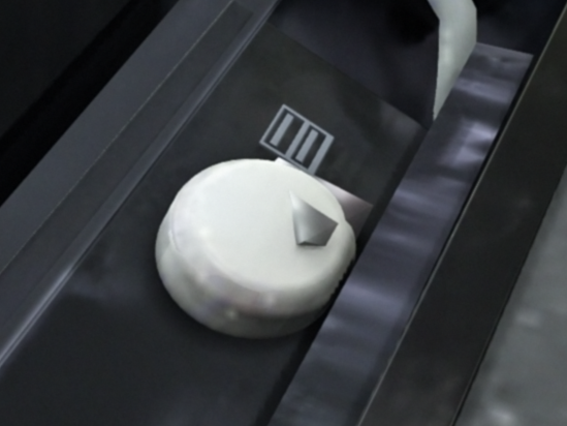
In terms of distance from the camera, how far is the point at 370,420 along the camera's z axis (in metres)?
0.16

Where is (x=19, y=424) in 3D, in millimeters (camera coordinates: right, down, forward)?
(-49, 39, 179)

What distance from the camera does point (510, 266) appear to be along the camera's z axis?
0.18 metres

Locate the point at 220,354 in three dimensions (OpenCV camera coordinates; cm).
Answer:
(-1.3, 2.9, 20.1)

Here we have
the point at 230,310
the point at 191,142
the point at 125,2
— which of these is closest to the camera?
the point at 230,310

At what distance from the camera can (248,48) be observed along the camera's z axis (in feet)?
0.81

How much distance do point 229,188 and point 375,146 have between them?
5.5 cm

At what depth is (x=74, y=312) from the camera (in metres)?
0.19

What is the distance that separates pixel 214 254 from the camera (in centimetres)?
19.3

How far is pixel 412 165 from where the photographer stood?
0.22 metres

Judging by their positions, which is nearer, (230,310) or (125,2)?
(230,310)

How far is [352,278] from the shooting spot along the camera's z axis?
195 mm

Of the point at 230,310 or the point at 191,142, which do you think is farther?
the point at 191,142

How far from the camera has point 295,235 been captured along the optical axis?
202mm

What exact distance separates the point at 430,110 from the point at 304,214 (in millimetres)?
106

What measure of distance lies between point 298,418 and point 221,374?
2.9 centimetres
